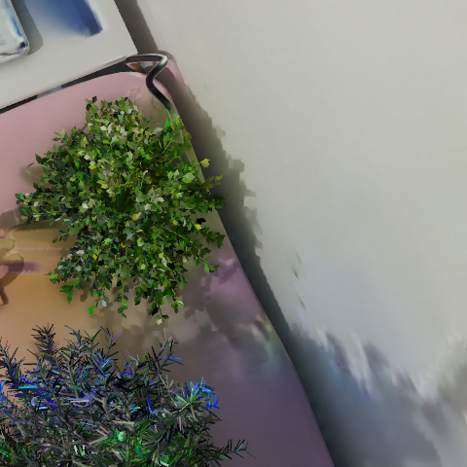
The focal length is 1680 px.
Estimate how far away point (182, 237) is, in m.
2.015
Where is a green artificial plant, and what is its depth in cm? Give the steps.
Location: (129, 205)
Opposite edges: (58, 283), (191, 142)
Size in the image = √((191 - 58)² + (283 - 142)²) = 194 px
Physical size ≈ 24.1 cm
Depth = focal length · physical size / size in the image = 1680 · 24.1 / 194 = 208.7 cm
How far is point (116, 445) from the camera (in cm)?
152.3
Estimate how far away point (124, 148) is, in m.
2.012
